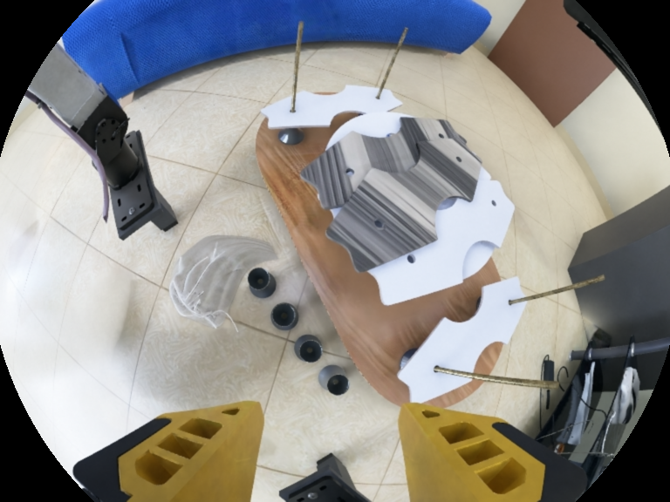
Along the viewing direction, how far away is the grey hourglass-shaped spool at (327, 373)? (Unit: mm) 403 mm
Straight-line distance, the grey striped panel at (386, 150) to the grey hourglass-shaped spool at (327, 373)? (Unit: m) 0.386 m
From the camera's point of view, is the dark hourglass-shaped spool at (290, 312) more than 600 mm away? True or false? false
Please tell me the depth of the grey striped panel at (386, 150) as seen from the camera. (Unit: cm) 29.7 cm
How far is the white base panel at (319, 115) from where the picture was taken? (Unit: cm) 38.5 cm
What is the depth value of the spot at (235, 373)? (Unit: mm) 384 mm
